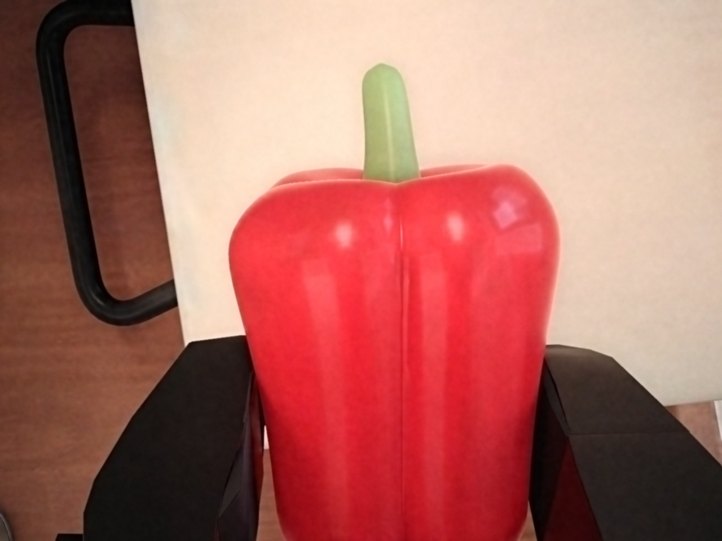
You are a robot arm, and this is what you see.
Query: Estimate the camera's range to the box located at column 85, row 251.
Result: 230 mm
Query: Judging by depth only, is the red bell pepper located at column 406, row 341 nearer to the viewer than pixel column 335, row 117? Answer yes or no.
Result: yes
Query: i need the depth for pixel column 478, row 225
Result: 87 mm
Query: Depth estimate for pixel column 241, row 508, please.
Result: 88 mm
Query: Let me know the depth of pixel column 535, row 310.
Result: 94 mm
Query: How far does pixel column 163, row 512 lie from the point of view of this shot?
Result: 83 mm
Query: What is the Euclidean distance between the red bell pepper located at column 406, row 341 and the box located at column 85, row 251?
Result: 166 mm
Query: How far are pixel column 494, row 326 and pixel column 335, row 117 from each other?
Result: 84 mm
